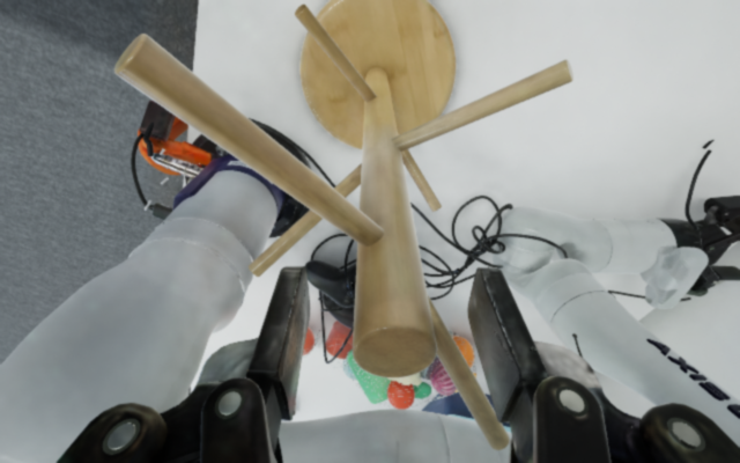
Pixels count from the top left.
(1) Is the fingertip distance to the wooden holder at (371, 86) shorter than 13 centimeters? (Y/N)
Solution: N
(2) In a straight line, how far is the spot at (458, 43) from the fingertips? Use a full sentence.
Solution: The distance from the fingertips to the spot at (458, 43) is 33.2 centimeters.
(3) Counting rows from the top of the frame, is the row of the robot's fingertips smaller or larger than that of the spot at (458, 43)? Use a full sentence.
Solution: The row number is larger for the robot's fingertips.
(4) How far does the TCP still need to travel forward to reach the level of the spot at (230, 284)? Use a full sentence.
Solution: Along where the gripper points, the separation between its tips and the spot at (230, 284) is 11.1 centimeters.
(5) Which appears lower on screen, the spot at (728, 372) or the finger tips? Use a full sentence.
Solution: The spot at (728, 372) is lower in the camera image.
